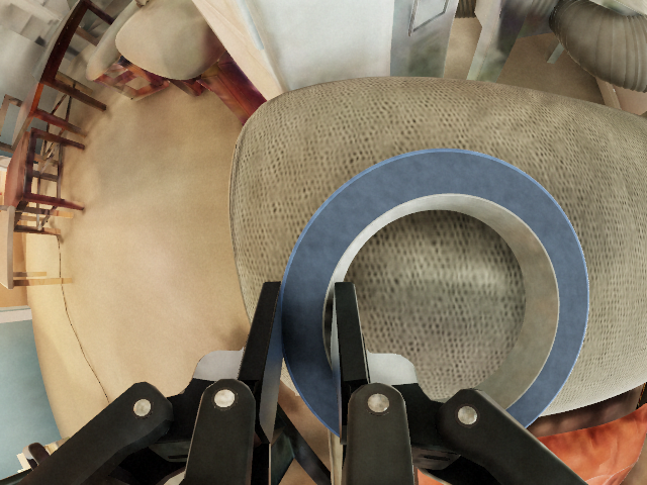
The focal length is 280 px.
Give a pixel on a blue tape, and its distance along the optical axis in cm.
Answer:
(566, 275), 6.4 cm

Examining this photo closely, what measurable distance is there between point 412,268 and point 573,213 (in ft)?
0.278

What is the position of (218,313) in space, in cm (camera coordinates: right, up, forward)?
(-36.2, -24.7, 89.8)

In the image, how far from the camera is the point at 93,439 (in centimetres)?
3.4

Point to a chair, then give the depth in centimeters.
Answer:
(12, 205), 77.2 centimeters

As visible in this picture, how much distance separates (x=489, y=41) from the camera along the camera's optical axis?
27.0cm

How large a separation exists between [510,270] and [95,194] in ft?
5.556

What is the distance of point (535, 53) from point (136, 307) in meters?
1.929

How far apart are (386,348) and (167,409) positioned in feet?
0.332

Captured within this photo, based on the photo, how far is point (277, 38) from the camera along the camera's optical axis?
0.476ft

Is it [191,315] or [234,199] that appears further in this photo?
[191,315]

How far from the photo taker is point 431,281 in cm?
11.2

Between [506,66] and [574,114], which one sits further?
[506,66]

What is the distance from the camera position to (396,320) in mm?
119

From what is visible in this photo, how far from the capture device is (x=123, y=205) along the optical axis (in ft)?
3.475

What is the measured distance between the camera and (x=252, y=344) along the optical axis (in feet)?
0.213

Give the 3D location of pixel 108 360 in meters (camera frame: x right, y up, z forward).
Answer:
(-1.131, -0.620, 1.070)

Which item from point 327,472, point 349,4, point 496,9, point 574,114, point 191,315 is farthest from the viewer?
point 191,315

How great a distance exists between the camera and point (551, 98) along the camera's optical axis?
118mm
